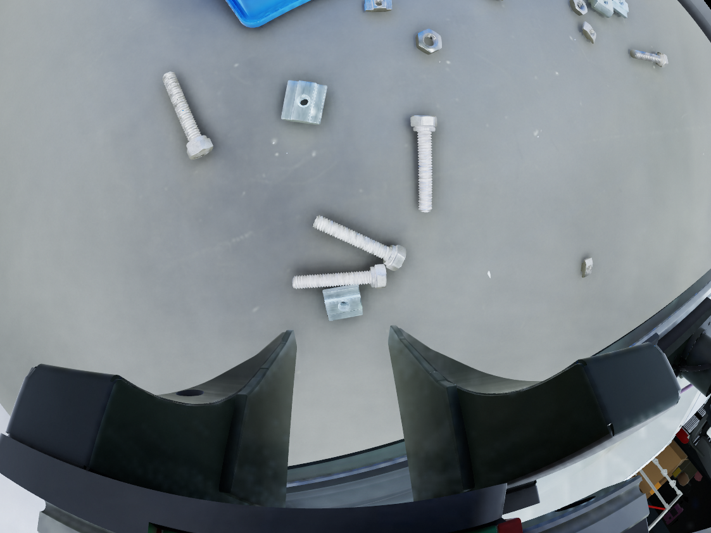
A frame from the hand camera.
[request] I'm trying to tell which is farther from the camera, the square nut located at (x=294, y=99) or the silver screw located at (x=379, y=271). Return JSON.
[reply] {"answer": "silver screw"}
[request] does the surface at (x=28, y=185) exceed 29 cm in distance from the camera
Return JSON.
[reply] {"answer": false}
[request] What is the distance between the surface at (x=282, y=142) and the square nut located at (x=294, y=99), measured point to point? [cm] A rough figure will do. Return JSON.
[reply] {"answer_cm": 2}
